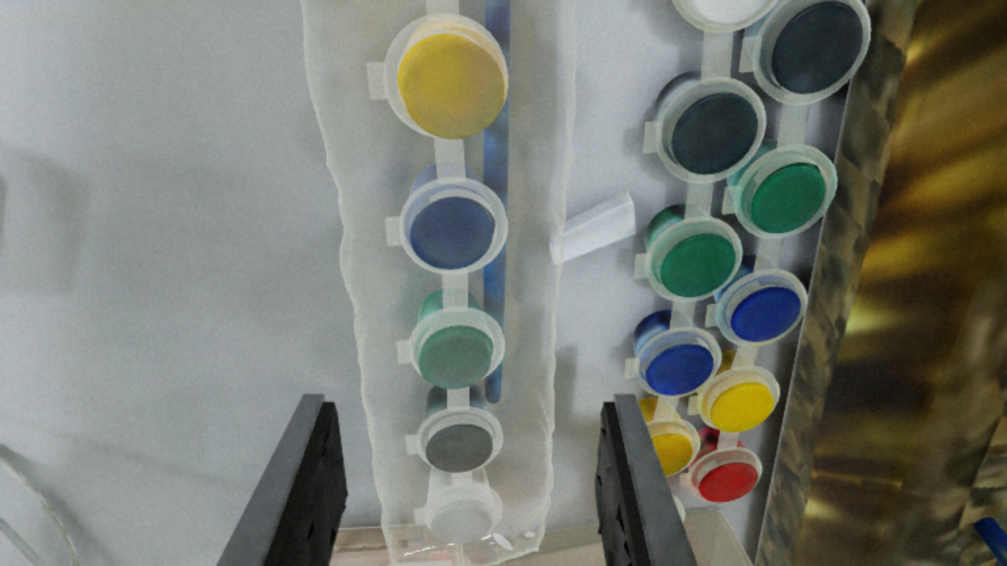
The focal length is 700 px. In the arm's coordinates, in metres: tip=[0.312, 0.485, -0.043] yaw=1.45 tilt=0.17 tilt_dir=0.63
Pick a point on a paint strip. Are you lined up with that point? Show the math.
Paint strip: pixel (700, 140)
Where the gripper would land: (464, 394)
Offset right in the picture ≈ 0.045 m
Offset up in the picture ≈ 0.053 m
Picture right, in the arm's axes = (cos(yaw), sin(yaw)) = (cos(1.45), sin(1.45)) = (0.121, 0.993)
Picture up, in the arm's axes = (-sin(yaw), cos(yaw)) = (-0.993, 0.121)
Move = offset right · picture right + offset up · picture up = 0.045 · (0.121, 0.993) + 0.053 · (-0.993, 0.121) = (-0.047, 0.051) m
Target = tip + move = (0.312, 0.485) + (-0.047, 0.051) = (0.265, 0.536) m
Distance to move = √((-0.047)² + 0.051²) = 0.069 m
Lined up (within 0.02 m)? 0.069 ≥ 0.02, so no
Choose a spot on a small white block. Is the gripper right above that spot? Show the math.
Small white block: pixel (620, 208)
Where the gripper would land: (464, 394)
Offset right in the picture ≈ 0.034 m
Offset up in the picture ≈ 0.033 m
Picture right, in the arm's axes = (cos(yaw), sin(yaw)) = (cos(1.45), sin(1.45)) = (0.121, 0.993)
Picture up, in the arm's axes = (-sin(yaw), cos(yaw)) = (-0.993, 0.121)
Move = offset right · picture right + offset up · picture up = 0.034 · (0.121, 0.993) + 0.033 · (-0.993, 0.121) = (-0.029, 0.038) m
Target = tip + move = (0.312, 0.485) + (-0.029, 0.038) = (0.283, 0.523) m
Distance to move = √((-0.029)² + 0.038²) = 0.048 m
Lined up (within 0.02 m)? 0.048 ≥ 0.02, so no
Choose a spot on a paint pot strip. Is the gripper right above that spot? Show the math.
Paint pot strip: pixel (405, 110)
Where the gripper would land: (464, 394)
Offset right in the picture ≈ -0.008 m
Offset up in the picture ≈ 0.064 m
Picture right, in the arm's axes = (cos(yaw), sin(yaw)) = (cos(1.45), sin(1.45)) = (0.121, 0.993)
Picture up, in the arm's axes = (-sin(yaw), cos(yaw)) = (-0.993, 0.121)
Move = offset right · picture right + offset up · picture up = -0.008 · (0.121, 0.993) + 0.064 · (-0.993, 0.121) = (-0.065, 0.000) m
Target = tip + move = (0.312, 0.485) + (-0.065, 0.000) = (0.247, 0.485) m
Distance to move = √((-0.065)² + 0.000²) = 0.065 m
Lined up (within 0.02 m)? 0.065 ≥ 0.02, so no
